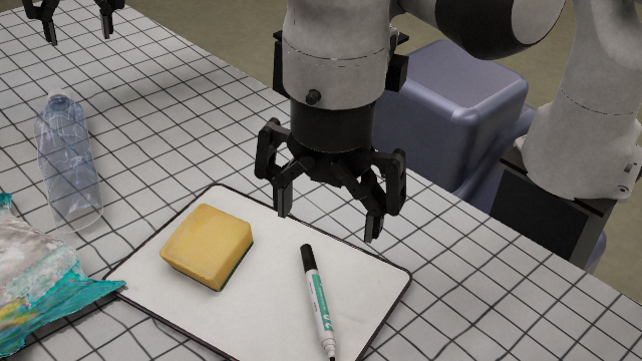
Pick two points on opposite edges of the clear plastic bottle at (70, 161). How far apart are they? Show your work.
Physical span ≈ 6.9 cm
Opposite edges: (39, 169), (93, 157)
Span in the image = √((93 - 39)² + (169 - 157)²) = 55 px
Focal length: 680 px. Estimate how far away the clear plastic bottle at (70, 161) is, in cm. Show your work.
Depth = focal length × physical span / span in the image = 680 × 6.9 / 55 = 85.3 cm
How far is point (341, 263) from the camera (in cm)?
84.1
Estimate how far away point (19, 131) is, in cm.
99.5
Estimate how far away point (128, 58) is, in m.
1.180
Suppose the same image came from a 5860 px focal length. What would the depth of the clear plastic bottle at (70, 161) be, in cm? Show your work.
Depth = focal length × physical span / span in the image = 5860 × 6.9 / 55 = 735.2 cm
